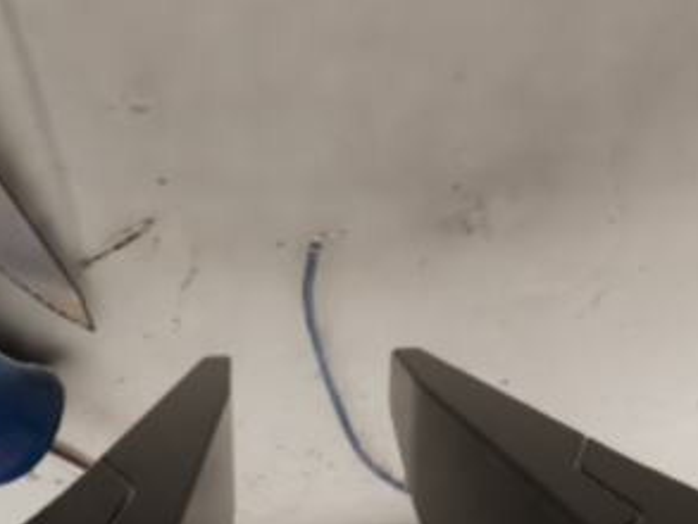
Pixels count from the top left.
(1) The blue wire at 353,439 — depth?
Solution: 0.168m
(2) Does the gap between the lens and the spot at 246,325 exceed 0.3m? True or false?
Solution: false
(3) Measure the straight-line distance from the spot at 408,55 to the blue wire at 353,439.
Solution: 0.100m
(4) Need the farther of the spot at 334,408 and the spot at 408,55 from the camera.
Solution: the spot at 334,408
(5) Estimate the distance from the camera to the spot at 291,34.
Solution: 0.089m
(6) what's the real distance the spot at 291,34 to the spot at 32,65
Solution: 0.034m
